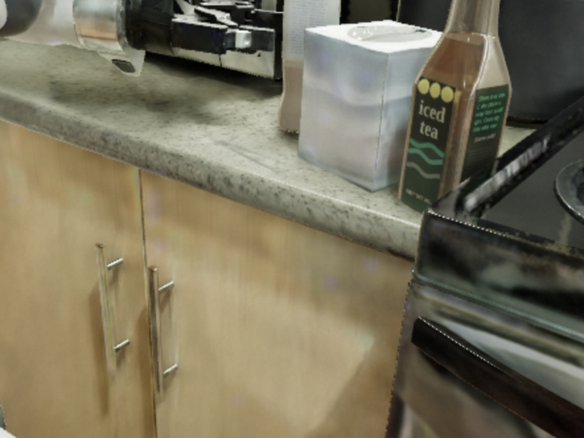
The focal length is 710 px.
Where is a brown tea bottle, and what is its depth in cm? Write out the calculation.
Pixel: (477, 102)
Opposite edges: (412, 89), (509, 102)
Apparent span = √((509 − 412)² + (102 − 89)²) = 98 px
Physical span ≈ 8.1 cm
Distance = focal length × physical span ÷ apparent span = 710 × 8.1 ÷ 98 = 58.7 cm
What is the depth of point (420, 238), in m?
0.50
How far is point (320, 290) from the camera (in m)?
0.74
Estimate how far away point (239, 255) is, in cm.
79.1
